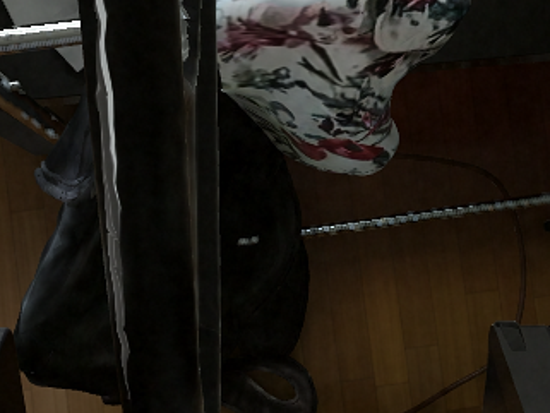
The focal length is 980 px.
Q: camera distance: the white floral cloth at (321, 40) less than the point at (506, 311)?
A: Yes
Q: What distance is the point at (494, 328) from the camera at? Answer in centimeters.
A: Looks like 8.8 cm.
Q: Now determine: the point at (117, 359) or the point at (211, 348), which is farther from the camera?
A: The farther one is the point at (211, 348).
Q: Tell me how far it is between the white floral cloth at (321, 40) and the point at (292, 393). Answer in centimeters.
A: Estimated: 90.7 cm.
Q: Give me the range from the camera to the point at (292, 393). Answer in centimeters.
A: Somewhere near 151.1 cm.
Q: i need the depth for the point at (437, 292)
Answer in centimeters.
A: The camera is 152.4 cm from the point at (437, 292).
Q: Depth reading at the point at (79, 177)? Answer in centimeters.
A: That's 75.1 cm.
